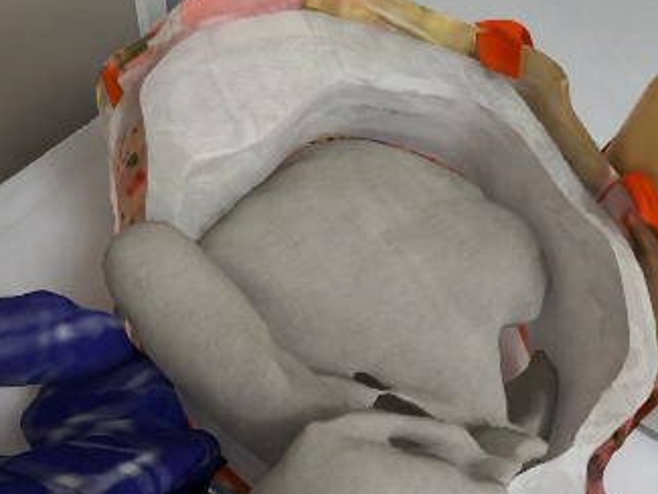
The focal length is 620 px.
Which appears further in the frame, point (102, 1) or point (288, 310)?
point (102, 1)

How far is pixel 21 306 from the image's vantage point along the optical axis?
14.06 inches

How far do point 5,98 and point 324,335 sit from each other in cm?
53.7

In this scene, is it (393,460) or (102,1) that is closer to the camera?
(393,460)

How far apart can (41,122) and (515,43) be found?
0.58 meters

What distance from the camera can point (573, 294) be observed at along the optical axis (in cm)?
43.3

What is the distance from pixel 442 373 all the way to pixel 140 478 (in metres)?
0.21

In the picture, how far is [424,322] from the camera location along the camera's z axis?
1.297 ft

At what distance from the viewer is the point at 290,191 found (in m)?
0.43

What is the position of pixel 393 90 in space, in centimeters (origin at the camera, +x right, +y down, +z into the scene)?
(5.0, -11.8, 49.5)

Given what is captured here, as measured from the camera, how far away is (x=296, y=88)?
1.533 ft

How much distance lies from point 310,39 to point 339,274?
19.4 cm

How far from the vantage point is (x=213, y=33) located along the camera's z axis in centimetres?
45.9

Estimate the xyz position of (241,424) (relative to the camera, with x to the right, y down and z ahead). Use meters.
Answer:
(-0.045, 0.093, 0.317)

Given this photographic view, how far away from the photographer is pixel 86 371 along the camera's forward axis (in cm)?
36.9

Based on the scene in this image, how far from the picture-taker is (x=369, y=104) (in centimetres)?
50.6

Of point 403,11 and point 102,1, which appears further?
point 102,1
